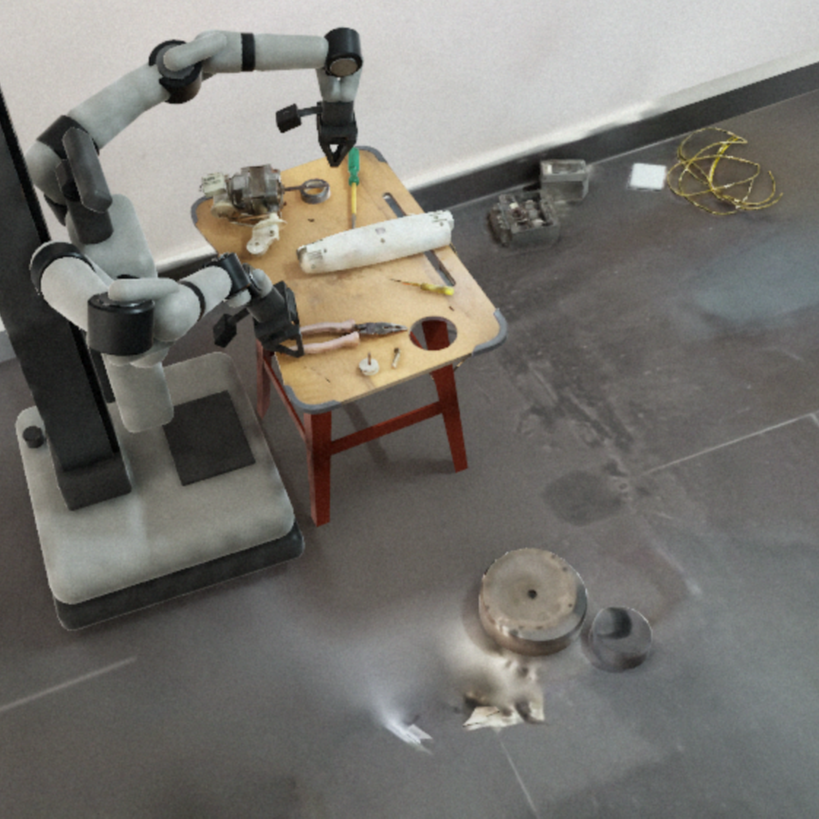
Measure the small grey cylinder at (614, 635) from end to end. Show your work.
True span ≈ 10.4 cm
Endpoints: (591, 627), (649, 647)
Apparent span = sqrt((649 - 591)^2 + (647 - 627)^2) = 61 px
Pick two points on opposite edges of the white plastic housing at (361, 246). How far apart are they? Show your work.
True span ≈ 28.4 cm
Endpoints: (299, 262), (453, 224)
Apparent span = sqrt((453 - 299)^2 + (262 - 224)^2) = 159 px
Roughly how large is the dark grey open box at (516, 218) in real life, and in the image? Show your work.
True span ≈ 15.6 cm
Endpoints: (492, 223), (557, 212)
Apparent span = sqrt((557 - 492)^2 + (223 - 212)^2) = 66 px
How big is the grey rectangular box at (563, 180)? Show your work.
True span ≈ 11.7 cm
Endpoints: (540, 180), (588, 180)
Apparent span = 588 - 540 = 48 px
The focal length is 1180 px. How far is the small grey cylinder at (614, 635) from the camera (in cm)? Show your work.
Depth = focal length * true span / apparent span = 1180 * 10.4 / 61 = 201.2 cm
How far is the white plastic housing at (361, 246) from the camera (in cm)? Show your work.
Depth = focal length * true span / apparent span = 1180 * 28.4 / 159 = 210.8 cm
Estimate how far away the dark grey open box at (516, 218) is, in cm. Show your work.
Depth = focal length * true span / apparent span = 1180 * 15.6 / 66 = 278.9 cm
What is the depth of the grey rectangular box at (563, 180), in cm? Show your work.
Depth = focal length * true span / apparent span = 1180 * 11.7 / 48 = 287.6 cm
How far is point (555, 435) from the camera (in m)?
2.470
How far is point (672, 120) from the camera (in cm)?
300.4
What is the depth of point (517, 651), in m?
2.153
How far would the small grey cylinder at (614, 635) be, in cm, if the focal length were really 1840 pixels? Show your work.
Depth = focal length * true span / apparent span = 1840 * 10.4 / 61 = 313.7 cm
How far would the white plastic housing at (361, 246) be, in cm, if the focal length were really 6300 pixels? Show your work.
Depth = focal length * true span / apparent span = 6300 * 28.4 / 159 = 1125.3 cm
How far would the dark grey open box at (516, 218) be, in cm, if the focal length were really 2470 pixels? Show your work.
Depth = focal length * true span / apparent span = 2470 * 15.6 / 66 = 583.8 cm
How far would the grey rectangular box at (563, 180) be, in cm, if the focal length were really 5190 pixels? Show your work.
Depth = focal length * true span / apparent span = 5190 * 11.7 / 48 = 1265.1 cm
